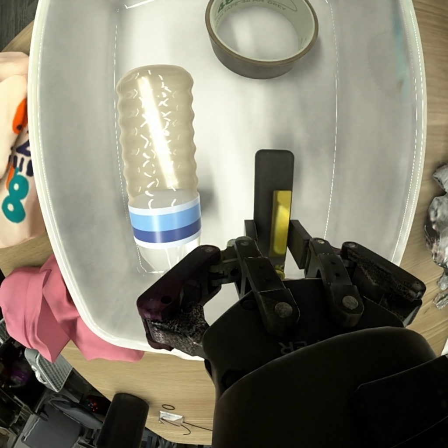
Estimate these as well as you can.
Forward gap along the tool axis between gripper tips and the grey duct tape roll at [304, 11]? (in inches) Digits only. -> 0.6
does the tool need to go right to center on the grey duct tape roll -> Yes.
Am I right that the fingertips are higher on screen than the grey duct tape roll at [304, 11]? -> No.
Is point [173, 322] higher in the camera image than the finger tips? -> No.
